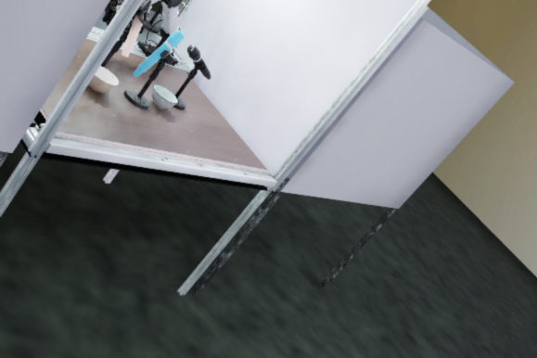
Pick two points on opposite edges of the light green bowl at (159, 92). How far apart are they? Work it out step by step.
True size: about 10.1 cm
Edge pixels: (152, 88), (171, 107)
Size in the image = sqrt((171 - 152)^2 + (107 - 88)^2) = 27 px
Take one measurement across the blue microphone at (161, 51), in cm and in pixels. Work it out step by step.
True size: about 23.2 cm
Edge pixels: (136, 76), (181, 33)
Size in the image = sqrt((181 - 136)^2 + (76 - 33)^2) = 62 px
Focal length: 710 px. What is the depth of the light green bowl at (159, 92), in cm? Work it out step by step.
Distance = focal length * true size / size in the image = 710 * 10.1 / 27 = 265.6 cm
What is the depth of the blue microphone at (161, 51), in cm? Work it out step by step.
Distance = focal length * true size / size in the image = 710 * 23.2 / 62 = 265.7 cm
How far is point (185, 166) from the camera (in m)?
2.575
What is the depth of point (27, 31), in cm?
175.5
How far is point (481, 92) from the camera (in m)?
3.704
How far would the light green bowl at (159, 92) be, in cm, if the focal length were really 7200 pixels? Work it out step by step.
Distance = focal length * true size / size in the image = 7200 * 10.1 / 27 = 2693.3 cm
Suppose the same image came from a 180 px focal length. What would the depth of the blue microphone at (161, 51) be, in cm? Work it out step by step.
Distance = focal length * true size / size in the image = 180 * 23.2 / 62 = 67.4 cm
